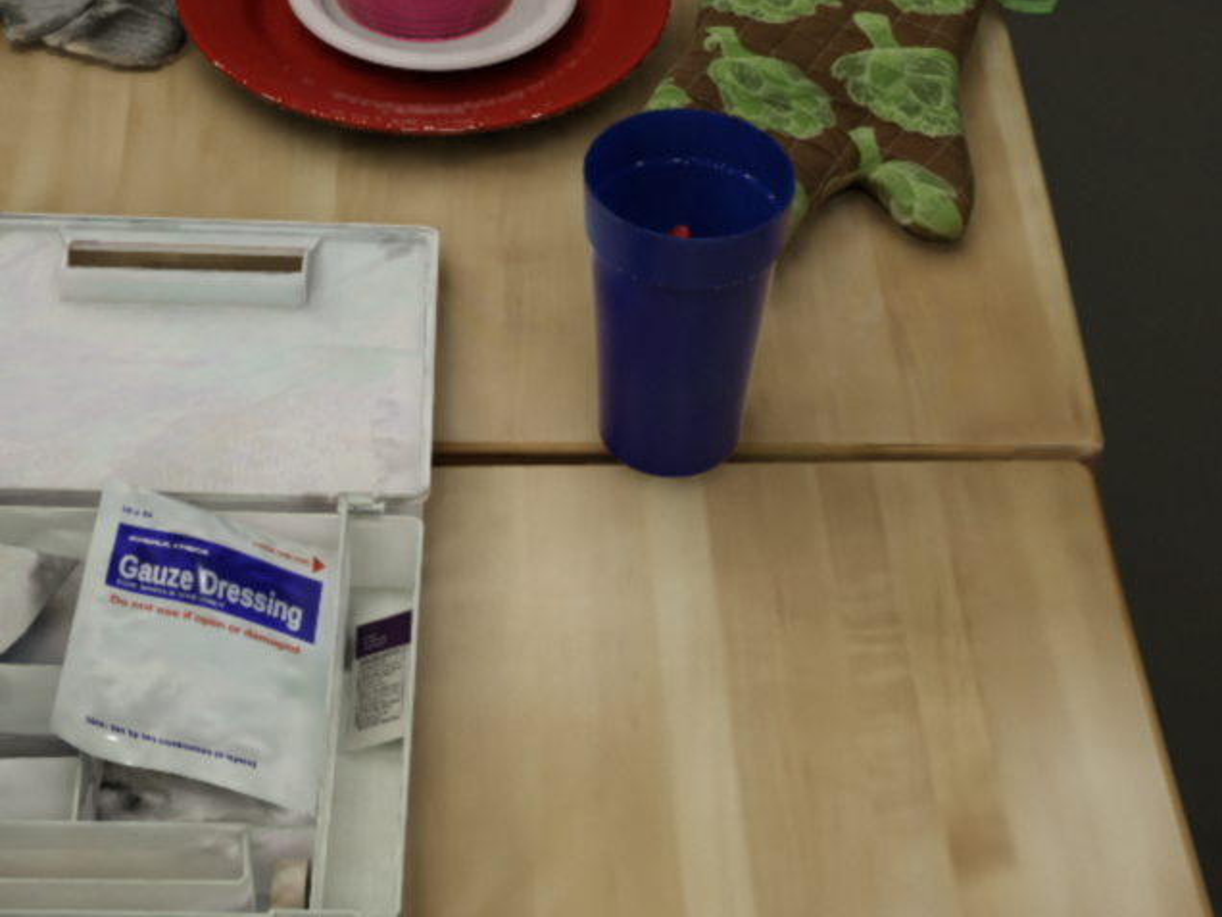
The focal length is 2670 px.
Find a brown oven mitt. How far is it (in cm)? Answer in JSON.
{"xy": [771, 41], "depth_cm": 138.4}
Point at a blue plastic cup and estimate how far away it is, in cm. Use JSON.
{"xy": [654, 375], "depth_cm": 113.4}
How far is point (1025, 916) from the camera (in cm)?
102.3
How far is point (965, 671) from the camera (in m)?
1.113
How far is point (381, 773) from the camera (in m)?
1.045
